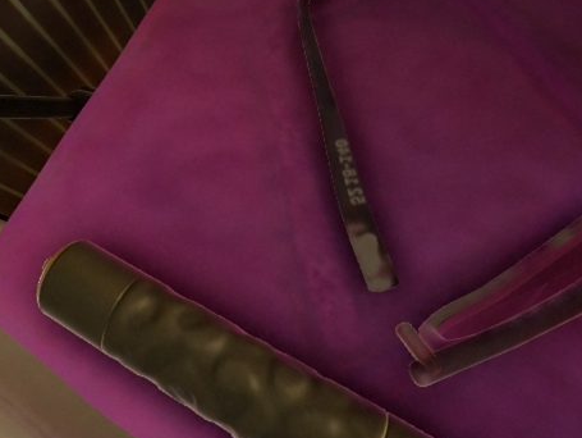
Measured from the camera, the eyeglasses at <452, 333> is 0.126m away.
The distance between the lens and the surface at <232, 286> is 0.150m.
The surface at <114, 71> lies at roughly 0.169m from the camera.
